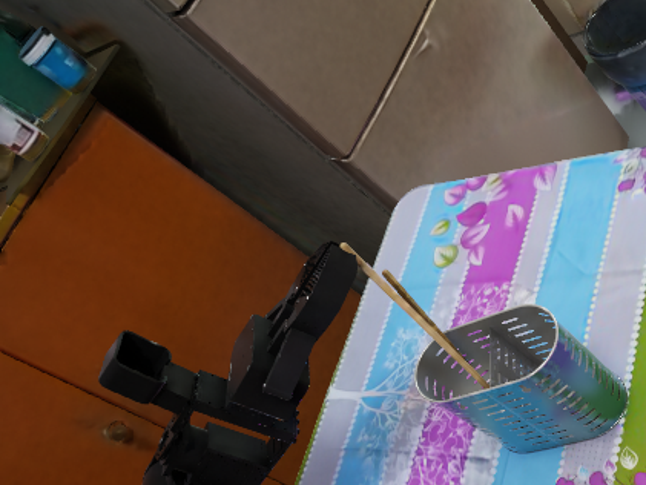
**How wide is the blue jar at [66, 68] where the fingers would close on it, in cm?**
5.4 centimetres

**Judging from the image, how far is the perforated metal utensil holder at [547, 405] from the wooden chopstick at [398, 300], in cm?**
16.6 centimetres

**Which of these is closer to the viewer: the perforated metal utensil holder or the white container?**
The perforated metal utensil holder

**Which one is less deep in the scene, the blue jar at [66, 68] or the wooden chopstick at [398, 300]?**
The wooden chopstick

